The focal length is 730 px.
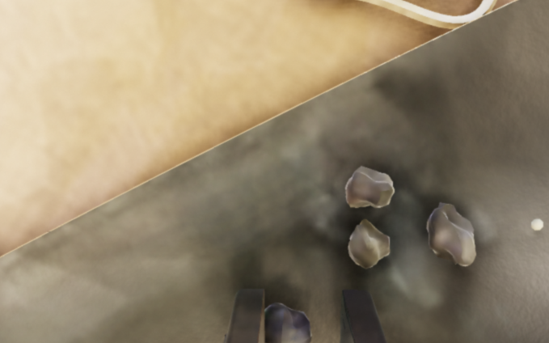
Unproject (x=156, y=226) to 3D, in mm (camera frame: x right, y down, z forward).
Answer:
(-27, 13, 167)

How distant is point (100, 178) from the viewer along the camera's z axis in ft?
0.62

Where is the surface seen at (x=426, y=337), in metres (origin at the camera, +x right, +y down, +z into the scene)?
(0.037, 0.040, 0.174)

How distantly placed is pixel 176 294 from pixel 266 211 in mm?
30

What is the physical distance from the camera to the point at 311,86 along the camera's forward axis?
0.18m

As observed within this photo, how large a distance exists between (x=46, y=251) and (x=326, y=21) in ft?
0.28

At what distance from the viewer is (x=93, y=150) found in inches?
7.41

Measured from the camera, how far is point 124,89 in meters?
0.18

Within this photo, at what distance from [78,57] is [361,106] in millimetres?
74

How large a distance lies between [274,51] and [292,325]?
0.07 metres

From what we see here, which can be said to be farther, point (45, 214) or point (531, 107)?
point (45, 214)

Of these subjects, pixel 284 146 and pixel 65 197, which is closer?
pixel 284 146

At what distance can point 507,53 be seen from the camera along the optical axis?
156mm

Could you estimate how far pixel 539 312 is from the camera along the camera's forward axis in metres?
0.17

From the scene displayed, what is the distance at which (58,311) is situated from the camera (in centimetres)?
17.0

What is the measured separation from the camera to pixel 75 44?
0.18 meters

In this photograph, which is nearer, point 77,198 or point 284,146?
point 284,146

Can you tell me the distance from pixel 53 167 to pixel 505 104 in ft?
0.37

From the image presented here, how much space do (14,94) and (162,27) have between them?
4.2 cm

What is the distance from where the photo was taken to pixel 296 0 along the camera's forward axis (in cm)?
18.1

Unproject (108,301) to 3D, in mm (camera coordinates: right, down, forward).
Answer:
(-39, 30, 172)
